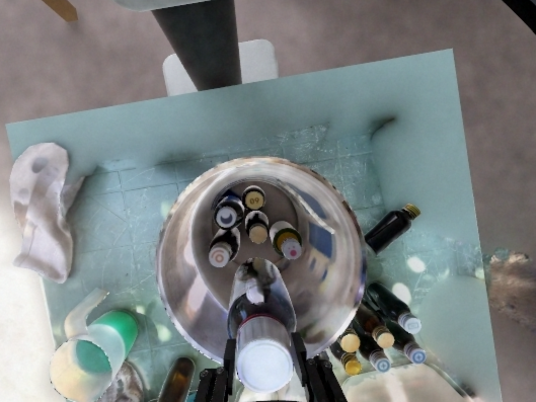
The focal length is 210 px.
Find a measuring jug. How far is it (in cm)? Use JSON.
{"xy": [68, 372], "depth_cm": 37.2}
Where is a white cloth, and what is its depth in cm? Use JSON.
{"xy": [42, 209], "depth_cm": 41.3}
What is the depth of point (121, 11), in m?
1.126
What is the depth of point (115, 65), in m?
1.135
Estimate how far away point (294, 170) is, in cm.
20.9
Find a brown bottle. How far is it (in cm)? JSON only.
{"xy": [173, 385], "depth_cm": 38.1}
